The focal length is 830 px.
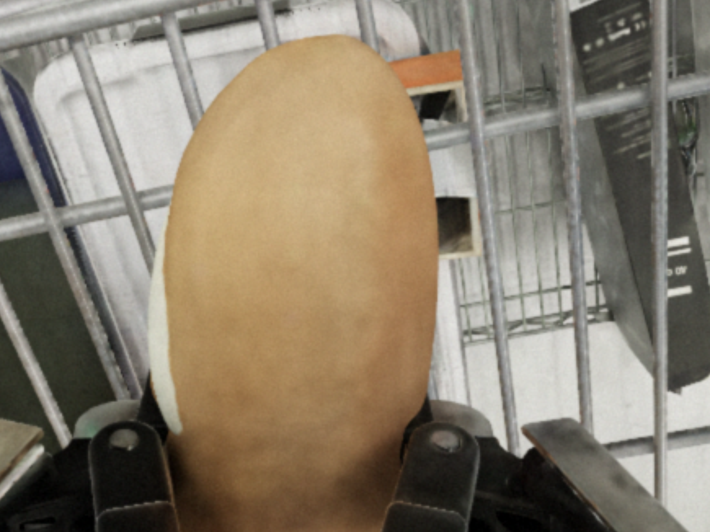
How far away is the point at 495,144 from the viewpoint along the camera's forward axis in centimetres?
97.2

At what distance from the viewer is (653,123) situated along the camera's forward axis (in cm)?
19.1

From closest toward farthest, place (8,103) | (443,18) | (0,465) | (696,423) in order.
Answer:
1. (0,465)
2. (8,103)
3. (443,18)
4. (696,423)

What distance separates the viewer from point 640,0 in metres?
0.643

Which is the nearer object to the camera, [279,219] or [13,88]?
[279,219]

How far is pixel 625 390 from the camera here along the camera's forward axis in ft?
3.808

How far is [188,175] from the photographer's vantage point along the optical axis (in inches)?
5.43

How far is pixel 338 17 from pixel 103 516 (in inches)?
19.68

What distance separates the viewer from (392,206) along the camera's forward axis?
0.133m

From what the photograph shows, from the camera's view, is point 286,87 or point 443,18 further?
point 443,18

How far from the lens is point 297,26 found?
574 millimetres

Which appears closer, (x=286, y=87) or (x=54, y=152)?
(x=286, y=87)

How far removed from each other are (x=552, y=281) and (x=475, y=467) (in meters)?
0.955

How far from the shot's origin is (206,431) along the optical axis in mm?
143

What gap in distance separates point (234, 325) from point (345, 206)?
2.7 cm

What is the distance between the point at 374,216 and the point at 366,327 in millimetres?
18

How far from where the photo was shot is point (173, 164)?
2.039 feet

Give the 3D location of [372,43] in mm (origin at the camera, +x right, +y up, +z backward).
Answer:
(4, 47, -176)

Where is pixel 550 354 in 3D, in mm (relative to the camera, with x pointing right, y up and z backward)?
(259, -118, -1122)

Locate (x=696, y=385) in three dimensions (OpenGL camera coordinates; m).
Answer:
(0.463, -0.164, -1.165)

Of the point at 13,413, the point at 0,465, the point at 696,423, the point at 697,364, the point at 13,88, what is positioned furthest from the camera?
the point at 696,423

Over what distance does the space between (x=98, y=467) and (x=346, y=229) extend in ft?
0.186

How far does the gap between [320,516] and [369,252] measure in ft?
0.165
